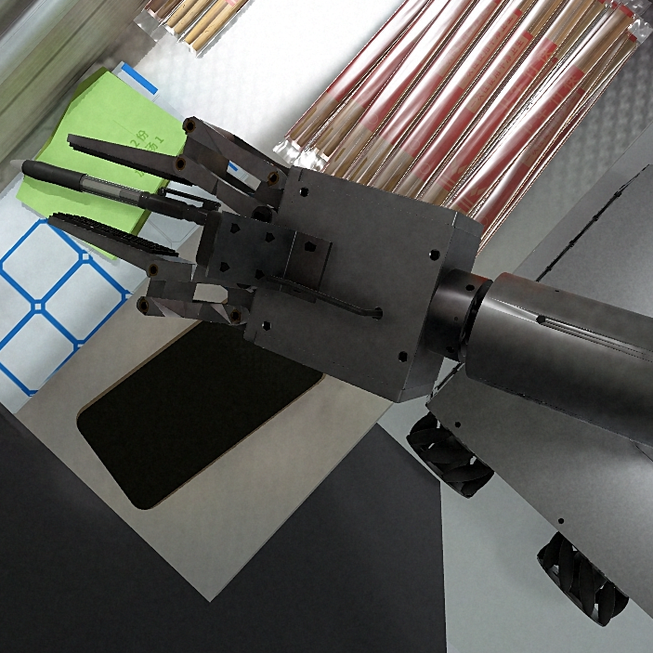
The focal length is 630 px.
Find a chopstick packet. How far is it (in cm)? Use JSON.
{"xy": [410, 77], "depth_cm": 37.3}
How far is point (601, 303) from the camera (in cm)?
24.3
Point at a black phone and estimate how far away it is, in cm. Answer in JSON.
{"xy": [238, 385], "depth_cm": 39.5}
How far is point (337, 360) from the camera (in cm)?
26.8
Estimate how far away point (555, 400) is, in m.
0.24
